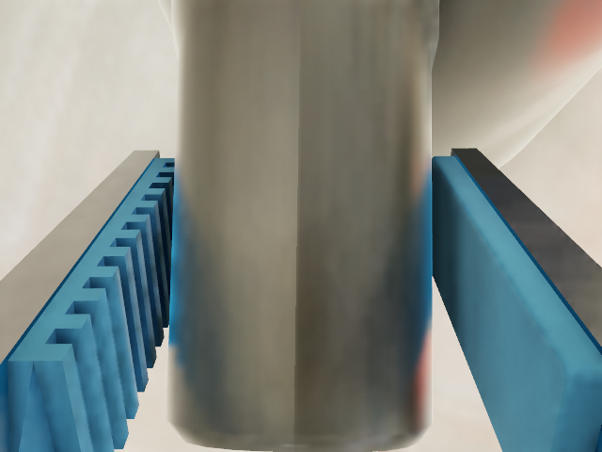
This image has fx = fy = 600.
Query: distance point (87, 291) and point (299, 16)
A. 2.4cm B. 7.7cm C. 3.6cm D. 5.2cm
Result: C. 3.6cm
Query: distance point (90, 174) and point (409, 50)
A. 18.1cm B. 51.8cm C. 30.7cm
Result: A. 18.1cm
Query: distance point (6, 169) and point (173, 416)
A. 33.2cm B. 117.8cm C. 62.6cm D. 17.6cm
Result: D. 17.6cm
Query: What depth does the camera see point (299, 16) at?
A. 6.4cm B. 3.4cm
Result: A. 6.4cm
